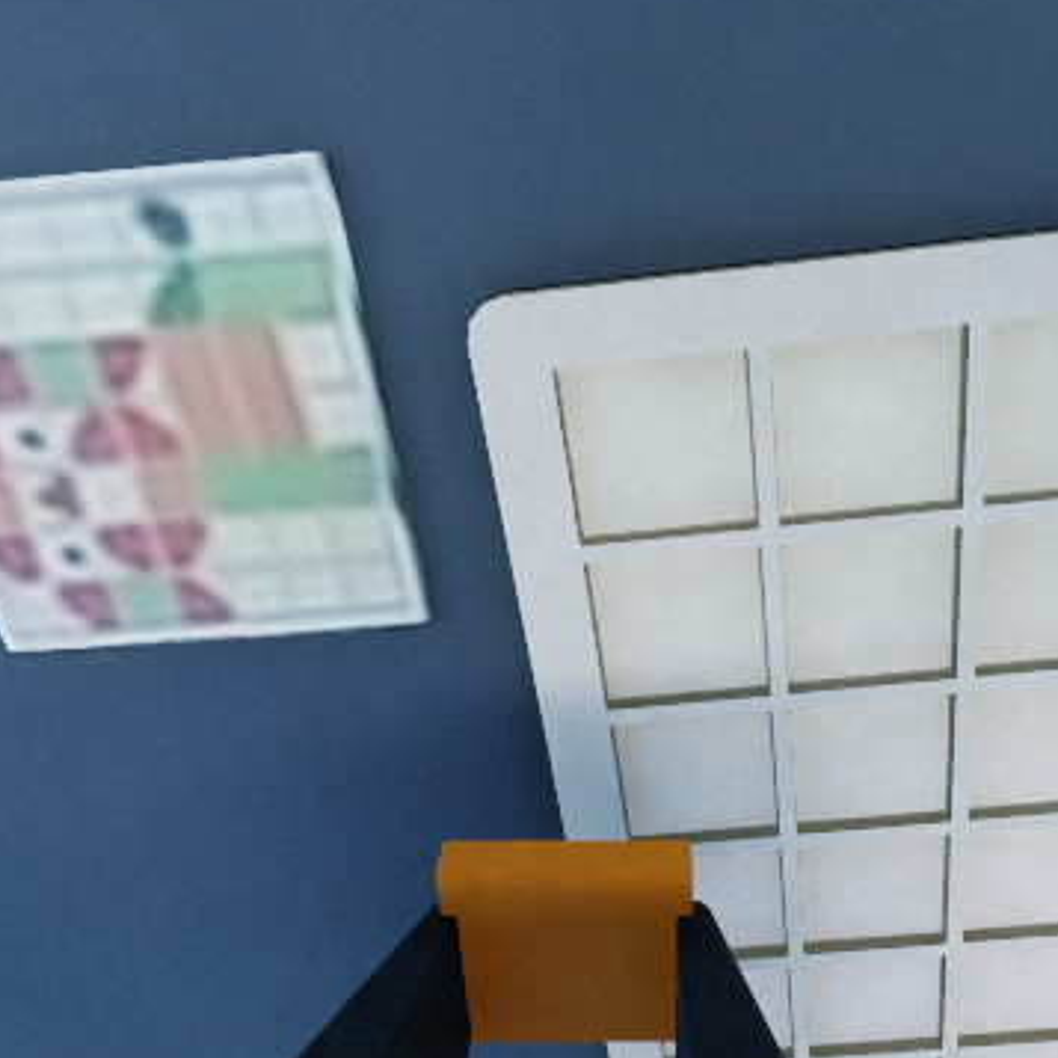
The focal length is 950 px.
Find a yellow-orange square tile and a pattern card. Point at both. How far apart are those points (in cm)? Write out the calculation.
Yellow-orange square tile: pixel (561, 929), depth ≈ 9.5 cm
Pattern card: pixel (146, 345), depth ≈ 12.8 cm
Gap in the image plane ≈ 8.9 cm
Depth gap = 12.8 - 9.5 = 3.3 cm
Straight-line distance = sqrt(gap in the image plane^2 + depth gap^2) = sqrt(8.9^2 + 3.3^2) = 9.5 cm
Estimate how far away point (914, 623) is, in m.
0.146
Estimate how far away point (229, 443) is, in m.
0.134
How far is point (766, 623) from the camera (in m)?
0.144
